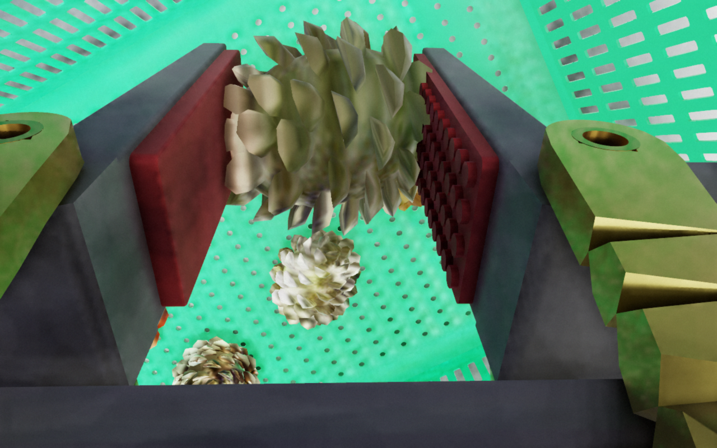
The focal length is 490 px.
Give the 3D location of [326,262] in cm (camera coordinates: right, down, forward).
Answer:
(-1.3, 1.6, 20.4)

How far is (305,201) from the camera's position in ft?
0.306

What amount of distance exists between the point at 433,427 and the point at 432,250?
0.686 feet

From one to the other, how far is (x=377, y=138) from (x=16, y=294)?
5.5 cm

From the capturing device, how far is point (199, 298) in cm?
23.6

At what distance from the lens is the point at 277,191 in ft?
0.278

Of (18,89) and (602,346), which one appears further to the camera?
(18,89)

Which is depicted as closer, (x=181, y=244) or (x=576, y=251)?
(x=576, y=251)

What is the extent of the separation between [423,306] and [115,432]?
22.1cm

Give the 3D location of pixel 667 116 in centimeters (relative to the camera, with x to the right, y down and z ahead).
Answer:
(14.1, -4.9, 22.4)

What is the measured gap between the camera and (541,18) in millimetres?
199

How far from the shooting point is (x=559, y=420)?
2.5 centimetres

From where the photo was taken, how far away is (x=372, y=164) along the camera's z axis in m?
0.089

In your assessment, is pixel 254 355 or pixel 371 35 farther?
pixel 254 355

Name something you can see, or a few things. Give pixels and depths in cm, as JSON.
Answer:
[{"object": "frosted pine cone", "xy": [308, 289], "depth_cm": 20.6}]

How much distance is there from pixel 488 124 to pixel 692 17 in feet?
0.390

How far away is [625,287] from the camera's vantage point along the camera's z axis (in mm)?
28

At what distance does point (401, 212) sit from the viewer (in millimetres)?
227
